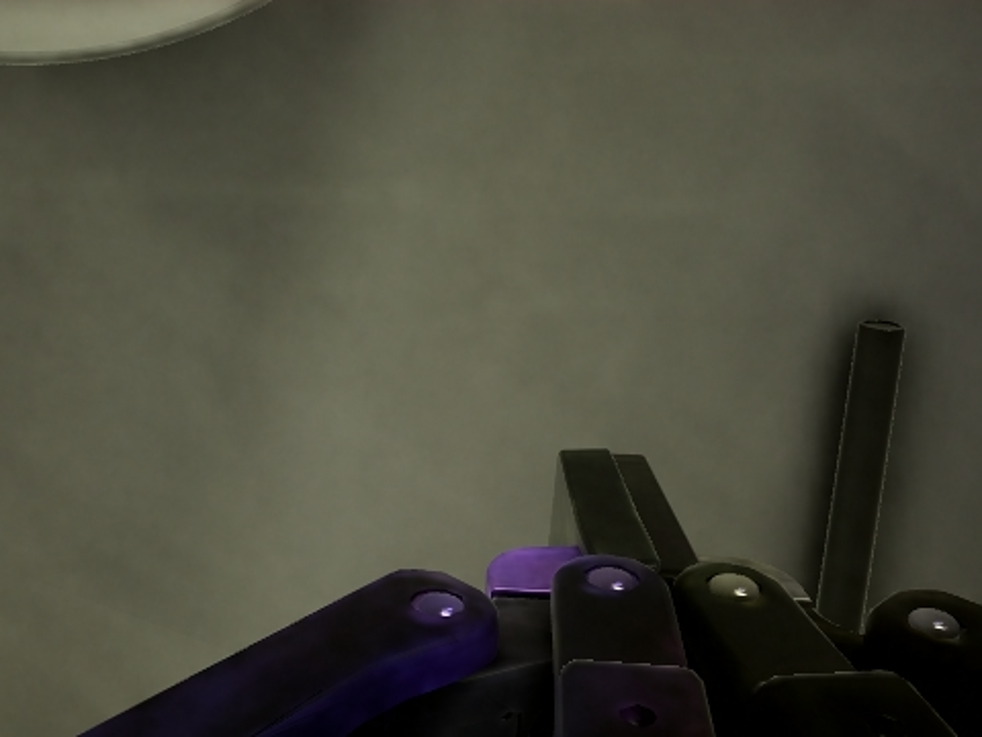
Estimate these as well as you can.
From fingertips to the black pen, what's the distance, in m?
0.110 m
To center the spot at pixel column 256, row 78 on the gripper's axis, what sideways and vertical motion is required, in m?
0.057 m to the left and 0.051 m up
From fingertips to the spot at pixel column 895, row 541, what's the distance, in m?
0.135 m
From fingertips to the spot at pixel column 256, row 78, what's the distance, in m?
0.123 m
